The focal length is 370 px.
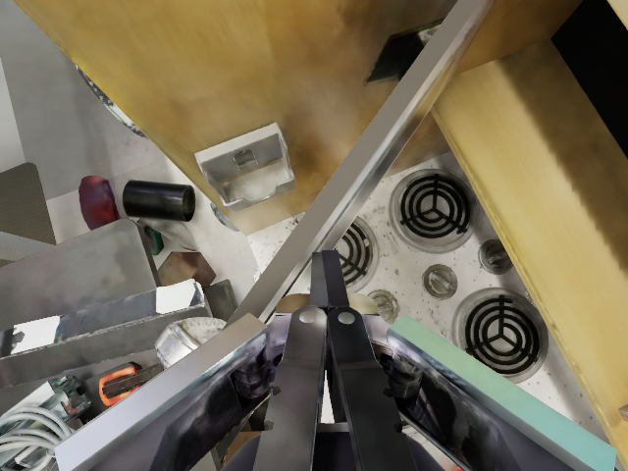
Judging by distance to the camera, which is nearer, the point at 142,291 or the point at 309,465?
the point at 309,465

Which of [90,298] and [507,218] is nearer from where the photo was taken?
[507,218]

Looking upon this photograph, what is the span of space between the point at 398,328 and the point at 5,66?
66.20 inches

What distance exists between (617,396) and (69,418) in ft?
1.58

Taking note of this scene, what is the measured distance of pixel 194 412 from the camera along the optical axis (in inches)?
3.72

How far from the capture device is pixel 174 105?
22.5 centimetres

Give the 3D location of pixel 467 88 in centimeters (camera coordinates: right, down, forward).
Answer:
(14.2, -13.6, 34.2)

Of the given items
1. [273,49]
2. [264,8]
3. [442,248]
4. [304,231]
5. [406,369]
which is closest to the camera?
[406,369]

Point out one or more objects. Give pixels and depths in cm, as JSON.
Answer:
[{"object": "stove knob", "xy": [444, 283], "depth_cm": 52.8}, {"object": "coiled grey cable", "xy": [20, 439], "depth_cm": 32.4}]

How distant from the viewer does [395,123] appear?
0.518 ft

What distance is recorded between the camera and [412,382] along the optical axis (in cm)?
11.2

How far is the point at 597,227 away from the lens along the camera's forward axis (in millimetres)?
314

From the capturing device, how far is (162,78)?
0.20 m

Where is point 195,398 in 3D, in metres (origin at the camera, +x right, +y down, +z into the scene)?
(-0.030, 0.041, 0.094)

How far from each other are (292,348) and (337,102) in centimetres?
24.4

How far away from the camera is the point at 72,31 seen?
6.15 inches

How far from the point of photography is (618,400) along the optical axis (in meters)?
0.29

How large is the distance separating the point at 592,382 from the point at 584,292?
0.07 meters
